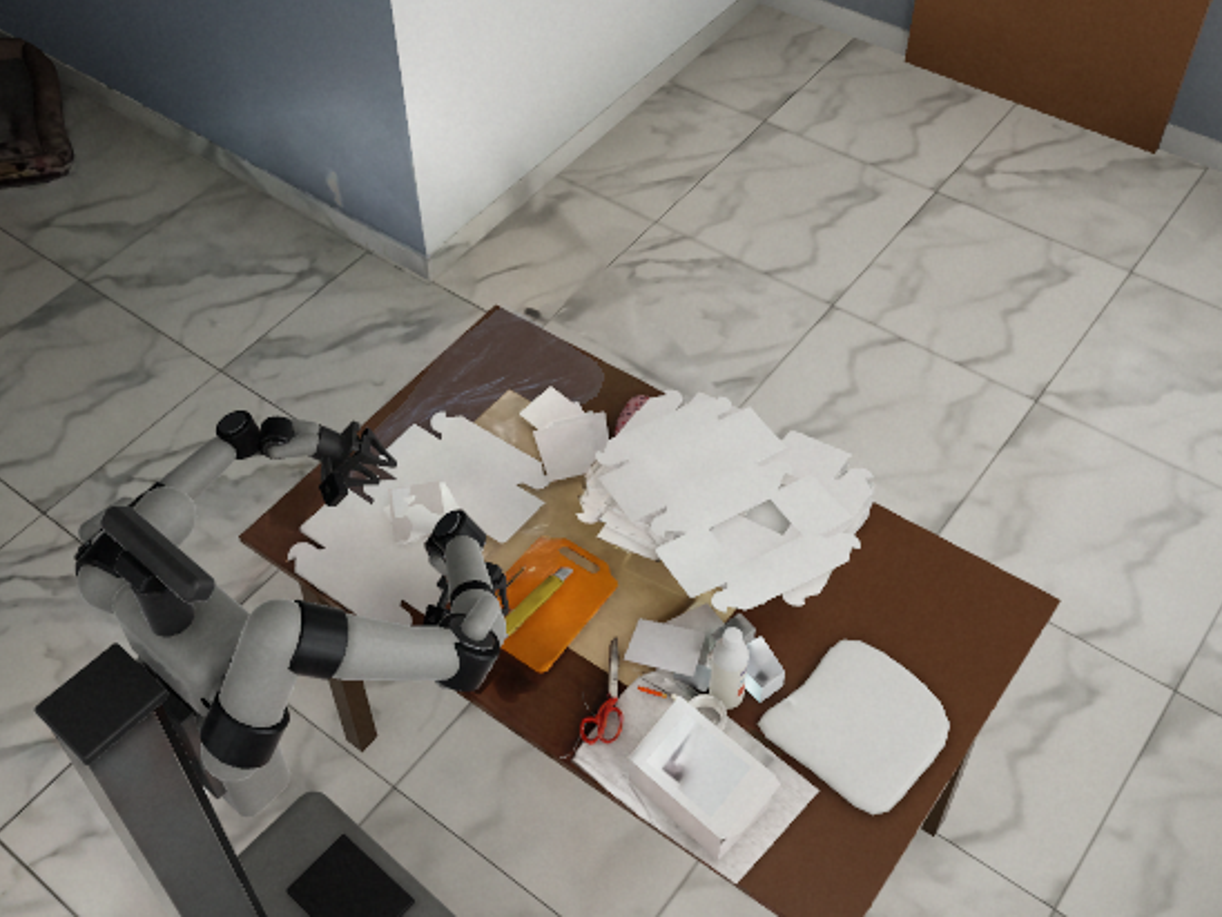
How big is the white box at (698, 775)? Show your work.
Physical span ≈ 19.3 cm
Edge pixels: (649, 731), (752, 823)
Span in pixels = √((752 − 649)² + (823 − 731)²) = 138 px
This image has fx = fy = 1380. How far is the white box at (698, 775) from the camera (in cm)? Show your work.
Distance = focal length × physical span ÷ span in pixels = 1380 × 19.3 ÷ 138 = 193.0 cm
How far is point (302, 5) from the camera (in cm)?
357.2
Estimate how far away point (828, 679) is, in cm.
217.1
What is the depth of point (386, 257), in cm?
406.3
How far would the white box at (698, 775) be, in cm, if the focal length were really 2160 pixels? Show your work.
Distance = focal length × physical span ÷ span in pixels = 2160 × 19.3 ÷ 138 = 302.1 cm
